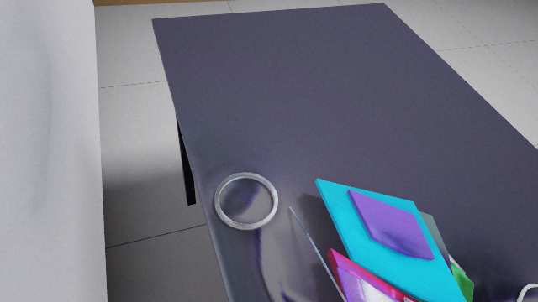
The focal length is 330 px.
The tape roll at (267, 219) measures 9 cm across.
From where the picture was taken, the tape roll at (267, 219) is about 44 cm away.
